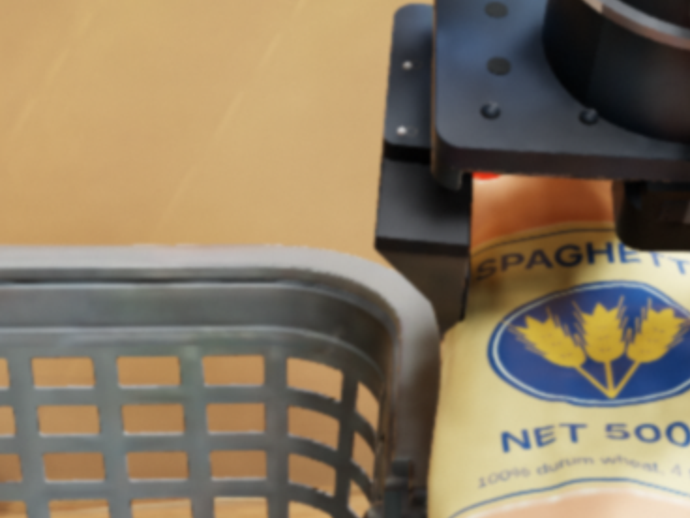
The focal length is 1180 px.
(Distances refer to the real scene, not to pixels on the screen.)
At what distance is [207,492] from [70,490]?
5.7 cm

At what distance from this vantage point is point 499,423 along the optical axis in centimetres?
25.5

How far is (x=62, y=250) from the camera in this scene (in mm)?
497

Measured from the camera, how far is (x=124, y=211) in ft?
2.36

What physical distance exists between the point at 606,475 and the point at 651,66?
0.264ft

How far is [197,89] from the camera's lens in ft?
2.27

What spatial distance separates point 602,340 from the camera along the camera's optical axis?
0.918ft

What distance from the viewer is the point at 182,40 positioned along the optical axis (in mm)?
679

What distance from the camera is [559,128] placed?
232mm

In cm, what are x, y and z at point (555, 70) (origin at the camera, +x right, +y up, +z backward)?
(4.3, 3.9, -24.0)

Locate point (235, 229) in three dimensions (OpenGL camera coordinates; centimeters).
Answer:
(-6.5, 1.7, -72.9)

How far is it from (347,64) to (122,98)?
0.13 meters

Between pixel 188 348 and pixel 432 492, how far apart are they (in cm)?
25.2

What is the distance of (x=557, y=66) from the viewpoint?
239 mm
